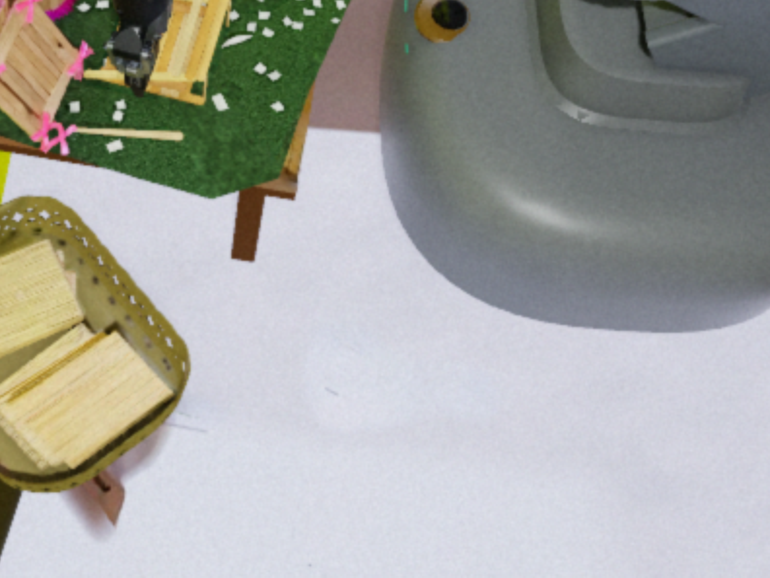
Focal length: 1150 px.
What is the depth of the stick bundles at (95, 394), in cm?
101.2
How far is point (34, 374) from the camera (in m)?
1.05
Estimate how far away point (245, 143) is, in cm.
113.0
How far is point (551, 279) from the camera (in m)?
1.24
